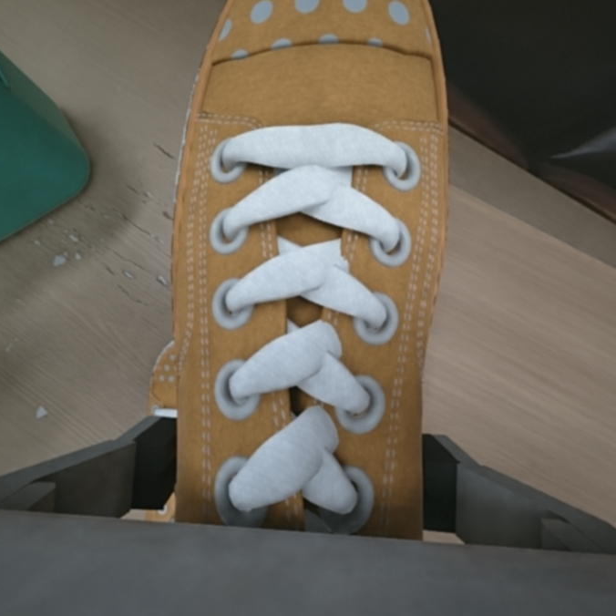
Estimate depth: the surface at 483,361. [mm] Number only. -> 140
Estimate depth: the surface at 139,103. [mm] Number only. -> 280
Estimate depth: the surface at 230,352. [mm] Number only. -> 51
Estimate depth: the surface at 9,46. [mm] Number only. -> 268
